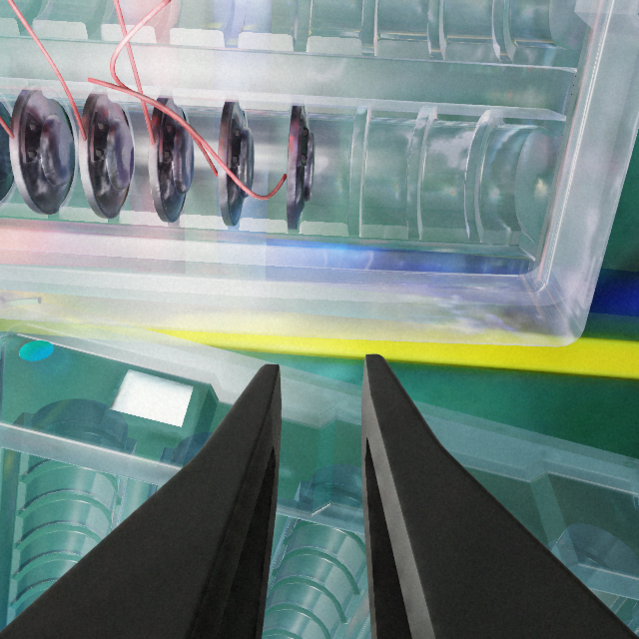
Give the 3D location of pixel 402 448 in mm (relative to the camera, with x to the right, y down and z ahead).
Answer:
(11, 16, 79)

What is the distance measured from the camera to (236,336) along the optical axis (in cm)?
25.3

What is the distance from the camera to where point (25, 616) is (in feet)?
0.181

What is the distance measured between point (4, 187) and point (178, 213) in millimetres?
59

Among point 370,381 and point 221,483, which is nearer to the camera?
point 221,483

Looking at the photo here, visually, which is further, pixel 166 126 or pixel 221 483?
pixel 166 126

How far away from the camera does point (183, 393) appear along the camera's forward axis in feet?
0.786

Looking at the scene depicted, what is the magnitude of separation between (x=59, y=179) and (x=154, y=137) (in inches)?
1.60

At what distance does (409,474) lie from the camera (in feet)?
0.239

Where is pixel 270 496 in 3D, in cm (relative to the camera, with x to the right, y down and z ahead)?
(-0.8, 3.0, 10.5)

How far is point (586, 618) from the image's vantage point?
0.052 m

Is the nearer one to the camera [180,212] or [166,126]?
[166,126]

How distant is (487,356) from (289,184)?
0.120m

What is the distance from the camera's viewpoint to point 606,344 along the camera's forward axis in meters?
0.249

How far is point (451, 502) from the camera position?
0.068 meters

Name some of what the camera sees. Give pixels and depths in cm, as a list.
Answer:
- black round speaker [306,144]: 18.4 cm

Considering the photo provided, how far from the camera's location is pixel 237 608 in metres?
0.096
